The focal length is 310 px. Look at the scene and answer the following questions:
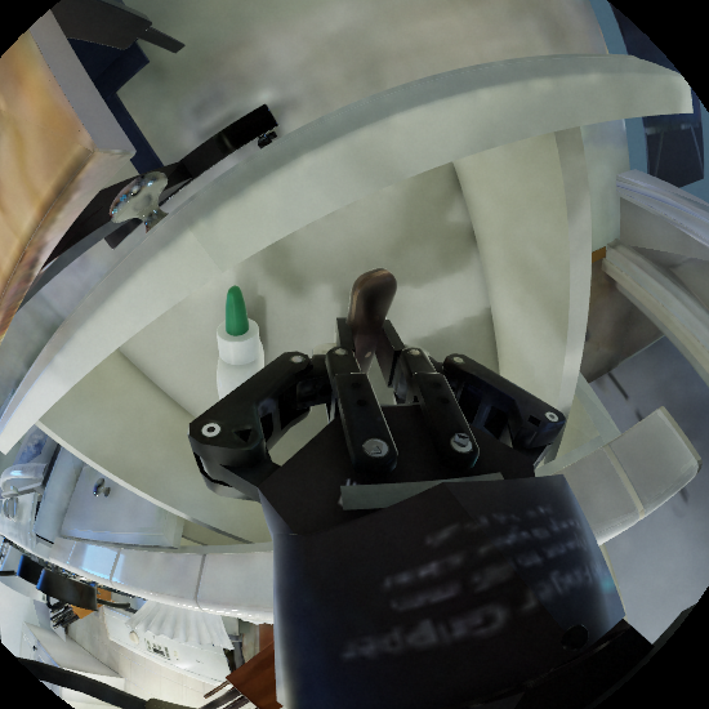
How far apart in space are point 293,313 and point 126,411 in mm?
157

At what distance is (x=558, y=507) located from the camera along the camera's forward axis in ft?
0.13

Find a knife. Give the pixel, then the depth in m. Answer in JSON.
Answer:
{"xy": [373, 308], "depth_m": 0.141}

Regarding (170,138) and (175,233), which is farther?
(170,138)

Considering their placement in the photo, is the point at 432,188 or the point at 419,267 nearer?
the point at 432,188

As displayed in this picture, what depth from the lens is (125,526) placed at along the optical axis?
0.806 ft

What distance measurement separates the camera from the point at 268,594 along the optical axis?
0.494 ft

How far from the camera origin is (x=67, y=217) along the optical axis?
0.10 metres

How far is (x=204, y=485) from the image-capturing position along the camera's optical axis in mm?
240

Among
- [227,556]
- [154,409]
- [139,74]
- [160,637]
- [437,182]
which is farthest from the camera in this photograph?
[160,637]

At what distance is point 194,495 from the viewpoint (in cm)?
22.3

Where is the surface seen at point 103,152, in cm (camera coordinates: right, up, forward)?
(-10.0, 8.2, 7.4)

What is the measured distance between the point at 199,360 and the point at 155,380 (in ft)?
0.19

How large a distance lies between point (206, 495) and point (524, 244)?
0.993 ft

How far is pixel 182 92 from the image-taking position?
0.52 metres

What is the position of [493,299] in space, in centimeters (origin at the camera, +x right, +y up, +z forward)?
(10.2, 3.9, 20.5)

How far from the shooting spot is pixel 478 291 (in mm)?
209

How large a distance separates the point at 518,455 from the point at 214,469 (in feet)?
0.31
